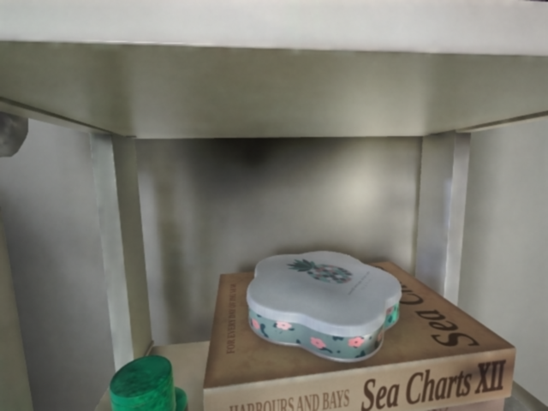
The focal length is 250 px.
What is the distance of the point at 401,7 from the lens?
0.238 ft

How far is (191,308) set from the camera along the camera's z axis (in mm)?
317

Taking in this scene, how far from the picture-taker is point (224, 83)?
9.6cm

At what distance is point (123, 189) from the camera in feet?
0.696

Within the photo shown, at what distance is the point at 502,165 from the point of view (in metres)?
0.293

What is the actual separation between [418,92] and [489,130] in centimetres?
25.3

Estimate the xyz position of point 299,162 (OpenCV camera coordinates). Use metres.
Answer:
(0.029, -0.050, 0.288)

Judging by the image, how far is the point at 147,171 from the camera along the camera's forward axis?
0.287m

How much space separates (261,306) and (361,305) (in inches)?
2.56

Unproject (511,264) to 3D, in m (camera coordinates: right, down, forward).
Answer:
(0.302, 0.075, 0.314)

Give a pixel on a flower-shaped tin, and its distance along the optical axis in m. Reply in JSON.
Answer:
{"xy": [337, 353], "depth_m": 0.144}

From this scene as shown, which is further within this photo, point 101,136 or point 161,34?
point 101,136

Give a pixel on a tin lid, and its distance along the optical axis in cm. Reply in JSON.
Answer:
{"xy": [347, 290], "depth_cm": 17.7}

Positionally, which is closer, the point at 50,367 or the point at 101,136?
the point at 101,136

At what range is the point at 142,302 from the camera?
24.2 centimetres

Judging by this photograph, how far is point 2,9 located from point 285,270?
7.76 inches

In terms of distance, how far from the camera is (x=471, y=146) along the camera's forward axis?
28.8cm

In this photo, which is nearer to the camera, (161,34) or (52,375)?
(161,34)

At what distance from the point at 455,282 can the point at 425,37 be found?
25.9 cm
